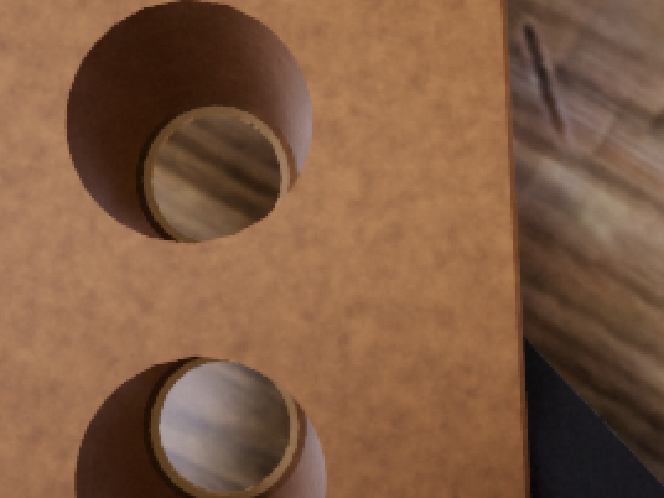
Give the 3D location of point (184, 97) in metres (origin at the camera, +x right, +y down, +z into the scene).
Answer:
(-0.017, -0.017, 0.101)

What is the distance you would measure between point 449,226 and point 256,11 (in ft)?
0.076

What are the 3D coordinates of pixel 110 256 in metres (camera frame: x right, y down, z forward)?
(-0.018, 0.001, 0.070)

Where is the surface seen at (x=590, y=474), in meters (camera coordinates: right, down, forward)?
(0.020, 0.018, 0.071)

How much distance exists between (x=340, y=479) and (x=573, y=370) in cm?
9.7

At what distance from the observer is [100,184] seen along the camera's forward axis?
0.080 meters

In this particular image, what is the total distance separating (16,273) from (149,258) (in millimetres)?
11

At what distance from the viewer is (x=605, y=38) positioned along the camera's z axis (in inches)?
6.36

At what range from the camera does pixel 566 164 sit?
16.0 cm

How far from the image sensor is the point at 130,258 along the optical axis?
0.070 meters

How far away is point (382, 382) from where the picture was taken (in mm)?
71

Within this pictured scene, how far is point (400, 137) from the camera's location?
0.072 meters

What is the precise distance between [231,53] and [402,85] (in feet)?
0.067

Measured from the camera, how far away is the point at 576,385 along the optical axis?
0.517 feet

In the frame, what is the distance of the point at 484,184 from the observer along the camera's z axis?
0.237 ft

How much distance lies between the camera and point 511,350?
0.235 ft
